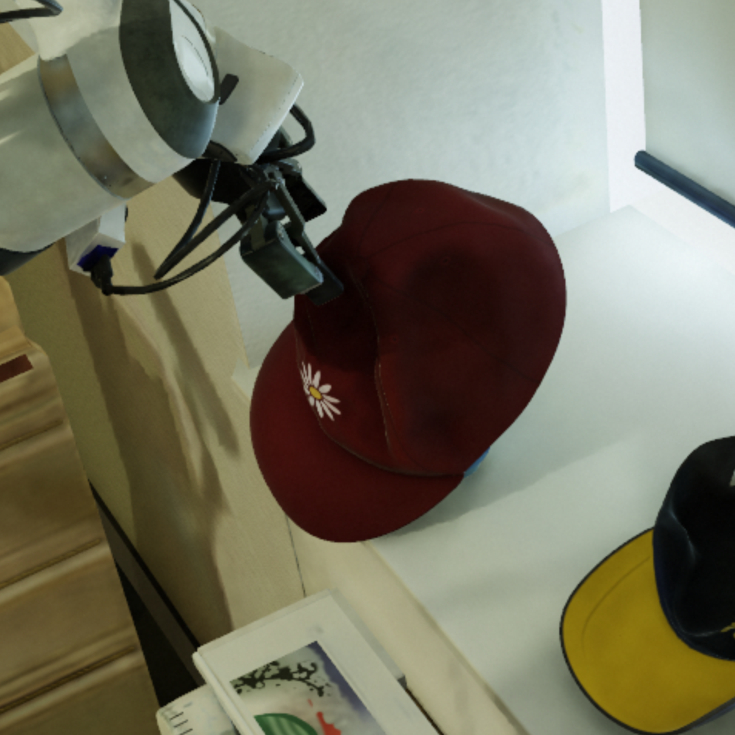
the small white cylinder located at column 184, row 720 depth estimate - 1.59 metres
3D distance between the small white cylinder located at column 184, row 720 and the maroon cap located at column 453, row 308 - 0.43 metres
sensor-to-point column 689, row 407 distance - 1.51 metres
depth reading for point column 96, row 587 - 1.97 metres
